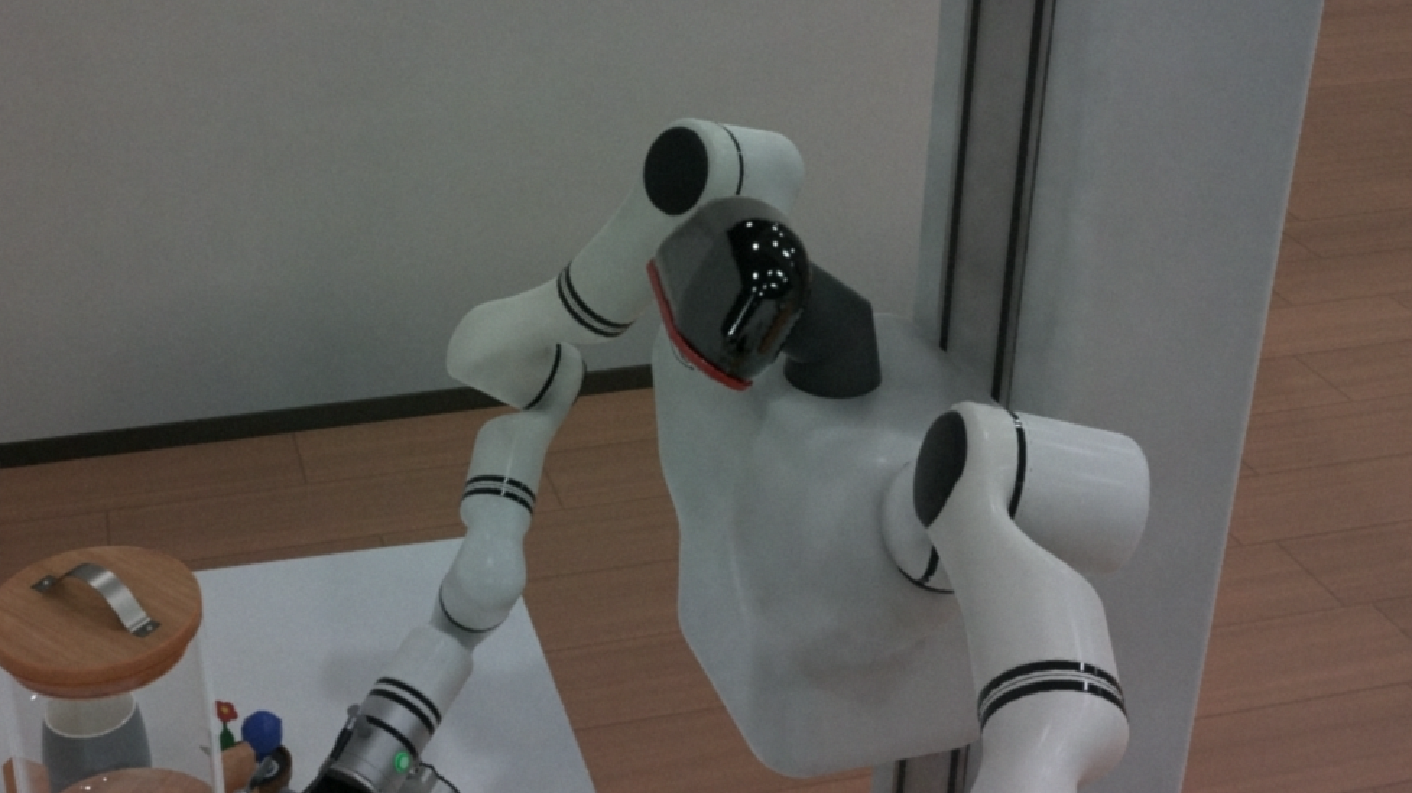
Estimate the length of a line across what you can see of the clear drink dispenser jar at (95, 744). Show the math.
Real span ≈ 14.6 cm
Opposite edges: (13, 760), (217, 723)
Span in the image = √((217 − 13)² + (760 − 723)²) = 207 px
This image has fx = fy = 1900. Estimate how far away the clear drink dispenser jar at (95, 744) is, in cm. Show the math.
Depth = focal length × real span / span in the image = 1900 × 14.6 / 207 = 134.0 cm
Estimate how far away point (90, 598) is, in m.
1.36
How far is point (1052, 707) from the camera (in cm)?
90.6
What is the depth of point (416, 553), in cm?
197.1
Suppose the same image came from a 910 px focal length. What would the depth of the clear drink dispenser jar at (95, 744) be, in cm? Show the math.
Depth = focal length × real span / span in the image = 910 × 14.6 / 207 = 64.2 cm
